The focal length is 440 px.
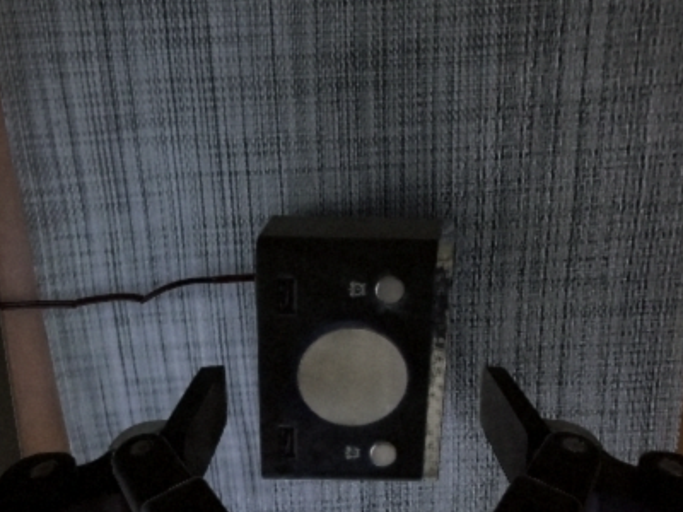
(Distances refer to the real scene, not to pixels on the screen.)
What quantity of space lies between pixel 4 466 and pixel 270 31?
1.254 ft

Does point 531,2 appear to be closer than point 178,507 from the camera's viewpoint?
No

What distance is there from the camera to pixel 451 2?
0.623 feet

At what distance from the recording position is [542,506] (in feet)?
0.264

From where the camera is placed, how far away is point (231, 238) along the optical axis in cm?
21.6

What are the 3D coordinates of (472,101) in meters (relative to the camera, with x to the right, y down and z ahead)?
(0.061, -0.072, 0.200)

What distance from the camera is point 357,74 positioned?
19.8 cm

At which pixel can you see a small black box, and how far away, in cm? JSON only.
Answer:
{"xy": [354, 342], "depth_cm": 15.5}

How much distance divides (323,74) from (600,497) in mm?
181

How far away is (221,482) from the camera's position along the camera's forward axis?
0.821ft

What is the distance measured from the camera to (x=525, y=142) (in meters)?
0.205

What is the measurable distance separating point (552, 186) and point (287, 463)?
0.560ft

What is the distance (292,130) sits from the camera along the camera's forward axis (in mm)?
204

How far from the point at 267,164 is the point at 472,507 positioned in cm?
22.2

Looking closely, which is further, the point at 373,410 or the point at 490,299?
the point at 490,299

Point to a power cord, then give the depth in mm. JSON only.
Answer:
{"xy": [2, 304], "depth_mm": 222}

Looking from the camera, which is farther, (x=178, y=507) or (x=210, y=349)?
(x=210, y=349)

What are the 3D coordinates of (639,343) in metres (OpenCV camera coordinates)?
(0.154, 0.045, 0.228)

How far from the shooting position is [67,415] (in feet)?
0.783
